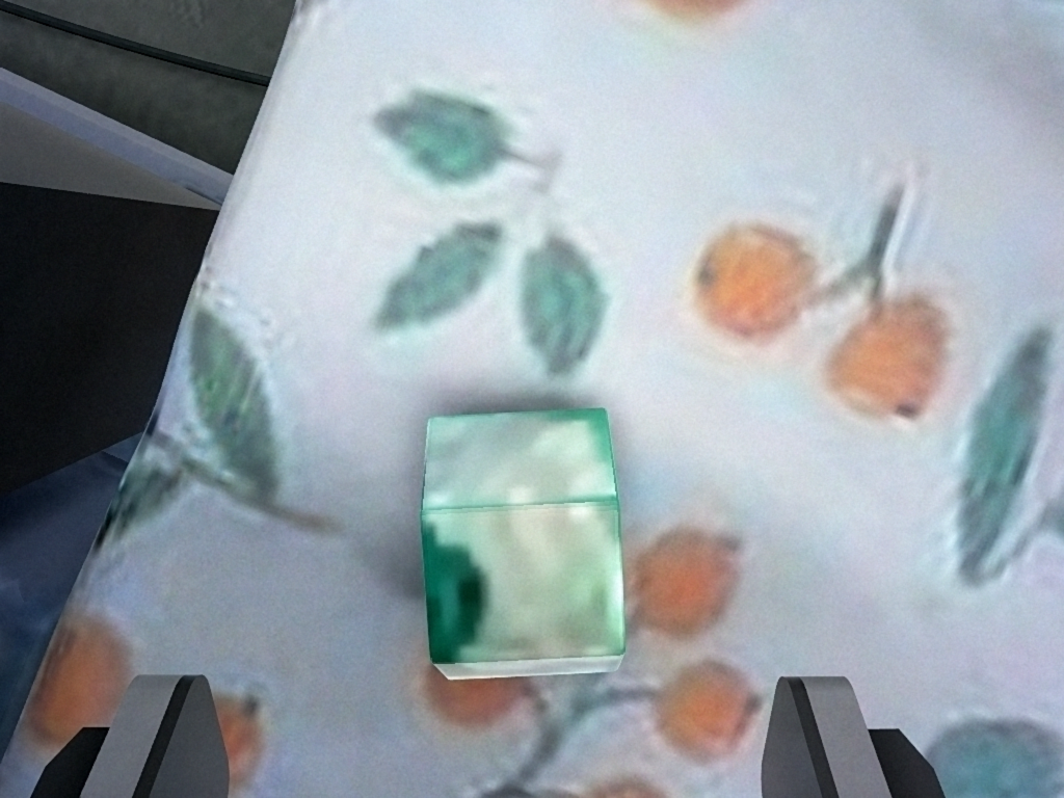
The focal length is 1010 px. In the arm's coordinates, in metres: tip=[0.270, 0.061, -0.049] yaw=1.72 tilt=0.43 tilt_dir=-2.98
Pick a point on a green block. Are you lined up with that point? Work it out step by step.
Green block: at (578, 430)
Spot straight below the gripper: (504, 607)
Gap right in the picture ≈ 0.012 m
Gap up in the picture ≈ 0.025 m
Picture right, in the arm's axes = (cos(yaw), sin(yaw)) = (cos(1.72), sin(1.72)) = (-0.149, 0.989)
Picture up, in the arm's axes = (-sin(yaw), cos(yaw)) = (-0.989, -0.149)
Move = gap right * picture right + gap up * picture up = 0.012 * (-0.149, 0.989) + 0.025 * (-0.989, -0.149) = (-0.027, 0.008) m
New position = tip + move = (0.270, 0.061) + (-0.027, 0.008) = (0.243, 0.069) m
Distance to move = sqrt((-0.027)^2 + 0.008^2) = 0.028 m
Lined up (within 0.02 m)? 0.028 >= 0.02, so no
